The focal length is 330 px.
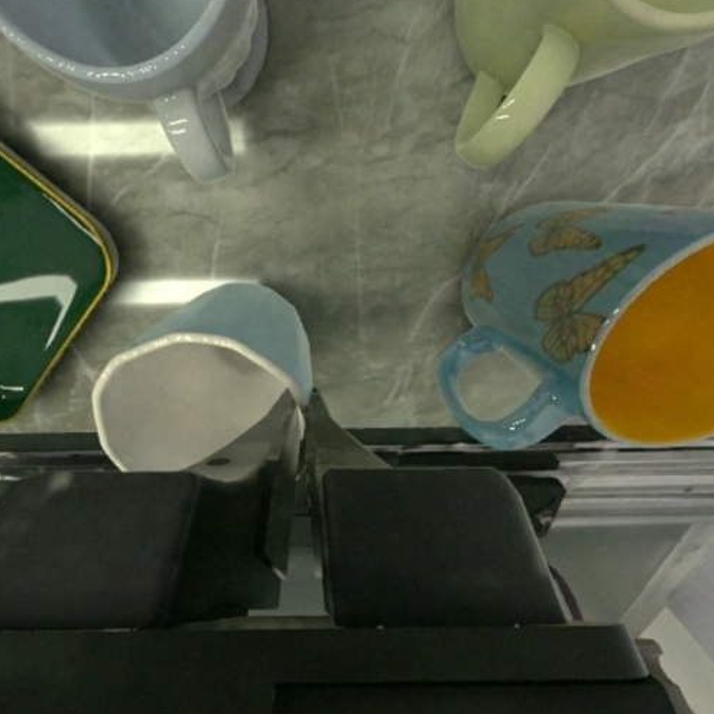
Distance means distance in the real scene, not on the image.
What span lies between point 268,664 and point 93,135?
0.244m

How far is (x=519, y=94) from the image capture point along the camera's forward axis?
4.52 inches

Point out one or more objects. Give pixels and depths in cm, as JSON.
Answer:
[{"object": "blue mug", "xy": [667, 308], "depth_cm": 18.4}]

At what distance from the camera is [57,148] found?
6.41 inches

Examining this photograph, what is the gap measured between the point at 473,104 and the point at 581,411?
13.9 centimetres

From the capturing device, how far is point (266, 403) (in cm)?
19.6

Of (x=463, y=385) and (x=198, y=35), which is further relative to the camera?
(x=463, y=385)

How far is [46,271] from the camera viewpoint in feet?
0.608

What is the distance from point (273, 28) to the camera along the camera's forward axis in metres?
0.157

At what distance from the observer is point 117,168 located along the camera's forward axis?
0.171 metres

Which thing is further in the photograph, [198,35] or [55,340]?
[55,340]

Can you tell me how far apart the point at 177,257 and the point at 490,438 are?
20.5cm

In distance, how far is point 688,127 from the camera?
8.02 inches

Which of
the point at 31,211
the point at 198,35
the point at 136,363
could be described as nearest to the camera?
the point at 198,35

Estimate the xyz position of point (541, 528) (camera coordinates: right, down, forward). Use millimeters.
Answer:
(162, 155, 319)

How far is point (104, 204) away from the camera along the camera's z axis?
0.583 ft

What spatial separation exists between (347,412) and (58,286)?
0.716ft

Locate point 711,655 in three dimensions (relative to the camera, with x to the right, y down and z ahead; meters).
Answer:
(0.376, 0.323, 0.404)
